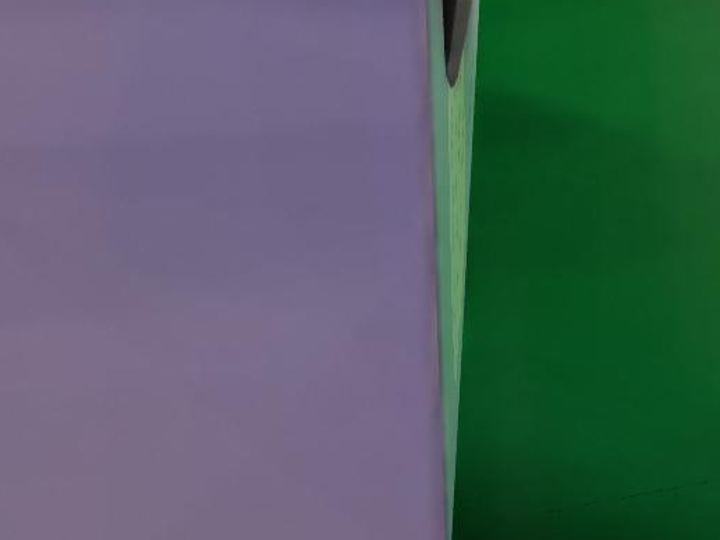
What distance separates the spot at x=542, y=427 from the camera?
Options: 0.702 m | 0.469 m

0.702 m

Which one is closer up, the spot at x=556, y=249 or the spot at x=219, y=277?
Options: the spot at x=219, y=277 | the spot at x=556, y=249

the spot at x=219, y=277

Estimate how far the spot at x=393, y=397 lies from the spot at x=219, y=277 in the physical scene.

0.017 m.

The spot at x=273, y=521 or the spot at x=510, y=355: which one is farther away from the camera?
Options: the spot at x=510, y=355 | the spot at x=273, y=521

the spot at x=510, y=355

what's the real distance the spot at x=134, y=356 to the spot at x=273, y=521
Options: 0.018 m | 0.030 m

0.018 m

